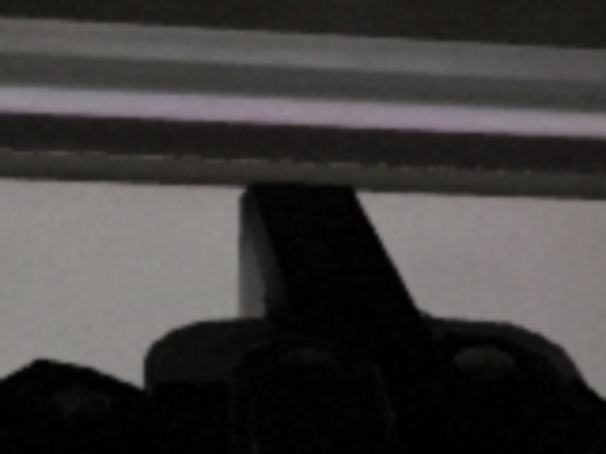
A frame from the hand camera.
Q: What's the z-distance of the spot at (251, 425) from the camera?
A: 118 millimetres
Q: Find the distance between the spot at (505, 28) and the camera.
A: 881 millimetres
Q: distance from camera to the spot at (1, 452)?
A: 113 millimetres
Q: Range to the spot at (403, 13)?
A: 865 millimetres
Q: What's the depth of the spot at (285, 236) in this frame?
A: 156 millimetres
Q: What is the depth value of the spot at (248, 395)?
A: 122 millimetres
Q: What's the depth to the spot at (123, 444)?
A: 116 millimetres
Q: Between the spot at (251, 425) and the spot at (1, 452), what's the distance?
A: 18 millimetres
